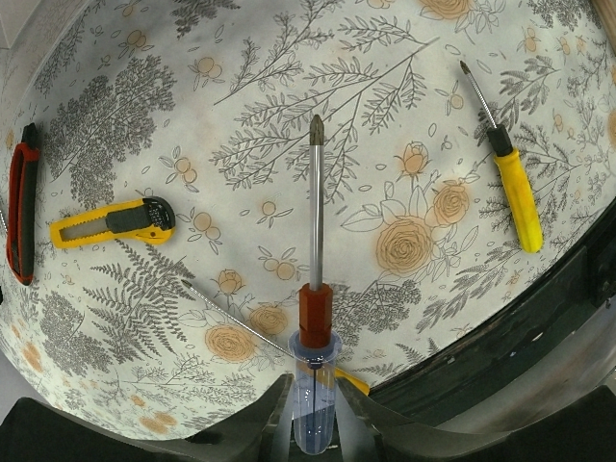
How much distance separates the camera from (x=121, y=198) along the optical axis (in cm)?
15.9

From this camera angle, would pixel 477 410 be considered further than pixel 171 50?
Yes

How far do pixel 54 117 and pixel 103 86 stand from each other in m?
0.06

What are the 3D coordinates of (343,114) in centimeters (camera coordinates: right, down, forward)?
(1.9, -6.5, 14.4)

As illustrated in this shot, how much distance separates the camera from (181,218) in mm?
164

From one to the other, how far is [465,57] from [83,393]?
1.741ft

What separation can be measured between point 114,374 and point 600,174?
0.53m

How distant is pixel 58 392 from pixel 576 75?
72.4cm

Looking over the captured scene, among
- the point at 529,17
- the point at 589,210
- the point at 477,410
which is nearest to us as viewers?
the point at 529,17

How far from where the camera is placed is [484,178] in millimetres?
156

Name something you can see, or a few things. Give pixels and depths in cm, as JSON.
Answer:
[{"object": "yellow-orange screwdriver", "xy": [238, 321], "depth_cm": 17.8}, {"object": "yellow utility knife", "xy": [144, 217], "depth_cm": 14.9}, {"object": "red utility knife", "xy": [23, 172], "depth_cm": 13.2}]

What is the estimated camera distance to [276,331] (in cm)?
19.3

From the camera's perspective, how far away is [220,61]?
0.436 feet

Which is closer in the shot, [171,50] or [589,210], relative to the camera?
[171,50]

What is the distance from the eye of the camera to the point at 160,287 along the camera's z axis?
0.595 feet

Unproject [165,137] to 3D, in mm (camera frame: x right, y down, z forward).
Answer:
(-86, -57, 147)

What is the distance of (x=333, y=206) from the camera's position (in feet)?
0.53

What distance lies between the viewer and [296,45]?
5.15 inches
